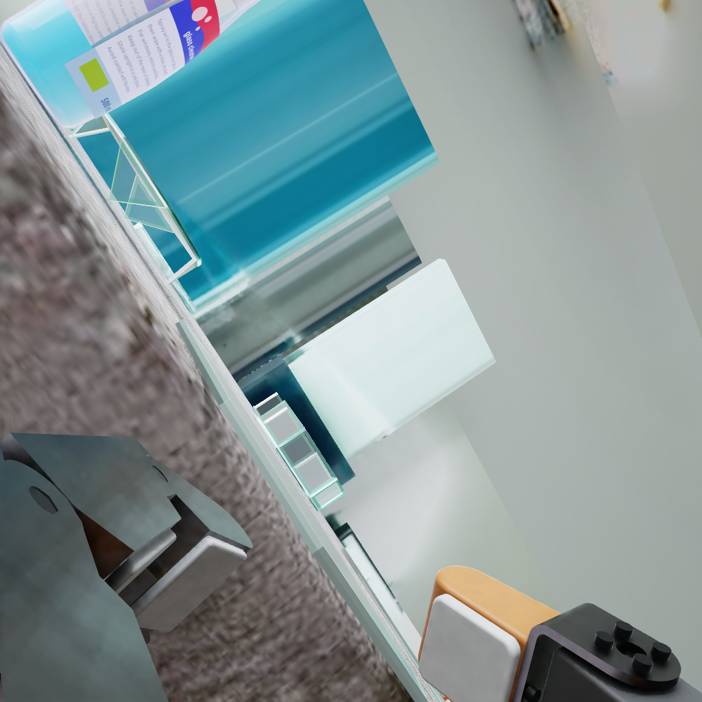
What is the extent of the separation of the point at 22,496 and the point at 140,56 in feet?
1.298

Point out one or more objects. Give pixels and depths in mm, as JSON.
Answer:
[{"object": "clear glass rectangle", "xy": [417, 664], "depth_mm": 719}, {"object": "clear octagonal glass box", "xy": [308, 467], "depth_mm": 870}]

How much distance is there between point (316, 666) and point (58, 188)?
17.2 cm

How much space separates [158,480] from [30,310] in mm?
71

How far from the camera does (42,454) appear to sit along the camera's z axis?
10.8 centimetres

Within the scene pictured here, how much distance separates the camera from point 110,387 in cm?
20.6

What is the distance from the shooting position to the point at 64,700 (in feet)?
0.215

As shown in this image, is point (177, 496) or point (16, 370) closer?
point (177, 496)

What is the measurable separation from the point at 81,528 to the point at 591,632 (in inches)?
4.40

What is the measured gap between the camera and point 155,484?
5.86 inches

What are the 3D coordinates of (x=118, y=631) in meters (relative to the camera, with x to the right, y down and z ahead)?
(-0.027, 0.032, 0.085)

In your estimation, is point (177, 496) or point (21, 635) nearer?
point (21, 635)

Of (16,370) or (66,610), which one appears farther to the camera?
(16,370)

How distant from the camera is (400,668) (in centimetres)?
22.1

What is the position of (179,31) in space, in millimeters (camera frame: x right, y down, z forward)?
(-100, -188, 433)

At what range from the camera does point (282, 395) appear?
2153mm

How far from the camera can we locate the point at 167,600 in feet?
0.545

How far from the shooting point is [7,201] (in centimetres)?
18.7
